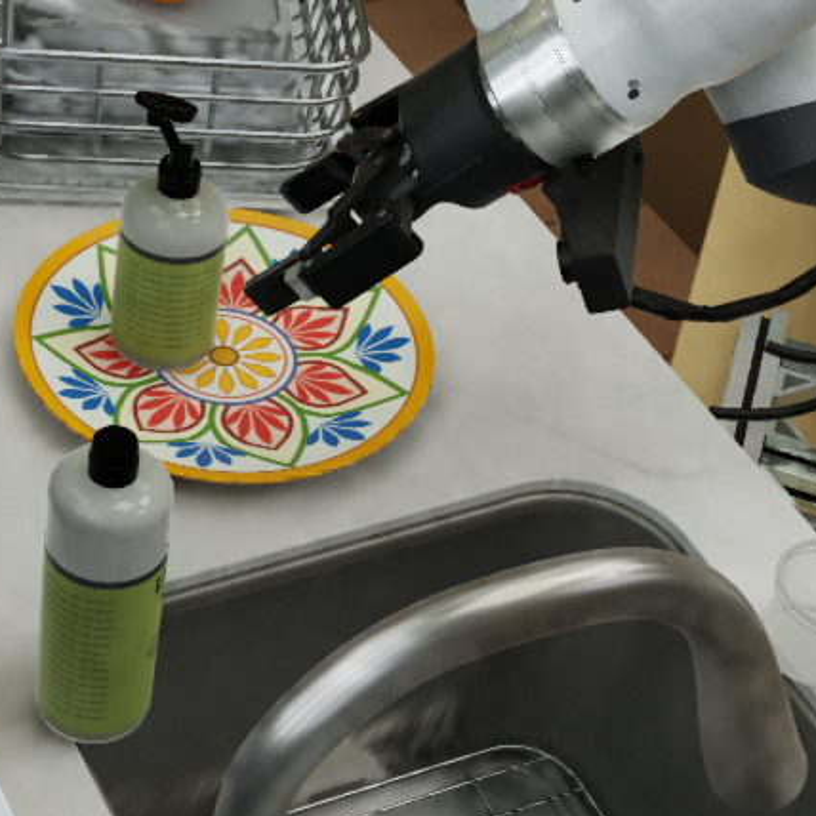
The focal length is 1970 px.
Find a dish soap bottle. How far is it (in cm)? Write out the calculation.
Pixel: (134, 523)
Opposite edges: (42, 589), (161, 599)
Size in pixels = sqrt((161 - 42)^2 + (599 - 589)^2) = 119 px
Physical size ≈ 6.0 cm
Distance from the camera = focal length * physical size / size in pixels = 1970 * 6.0 / 119 = 99.3 cm
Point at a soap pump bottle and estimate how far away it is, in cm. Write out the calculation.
Pixel: (191, 262)
Opposite edges: (114, 266), (222, 279)
Size in pixels = sqrt((222 - 114)^2 + (279 - 266)^2) = 109 px
Physical size ≈ 6.8 cm
Distance from the camera = focal length * physical size / size in pixels = 1970 * 6.8 / 109 = 122.9 cm
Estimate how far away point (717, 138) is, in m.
2.896
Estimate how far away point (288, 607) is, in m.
1.227
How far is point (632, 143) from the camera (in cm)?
104.0
